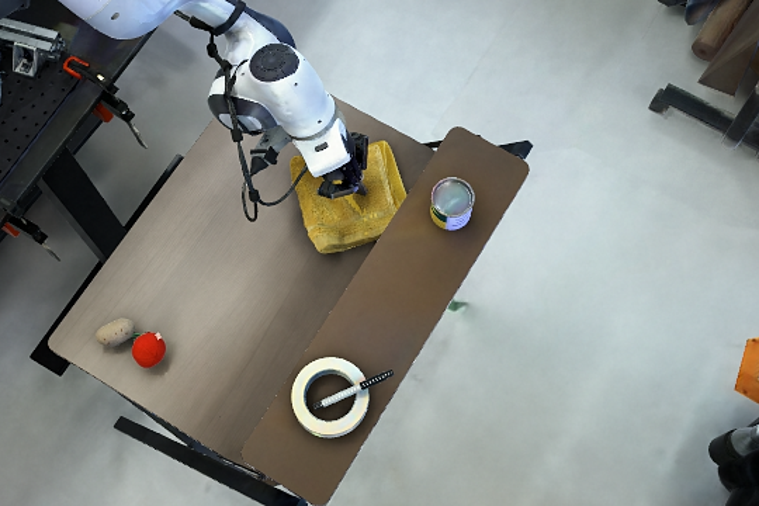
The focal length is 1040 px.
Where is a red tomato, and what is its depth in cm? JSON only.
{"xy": [148, 350], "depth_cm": 163.3}
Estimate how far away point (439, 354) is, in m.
2.415
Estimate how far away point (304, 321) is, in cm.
170.4
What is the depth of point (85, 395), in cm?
237.5
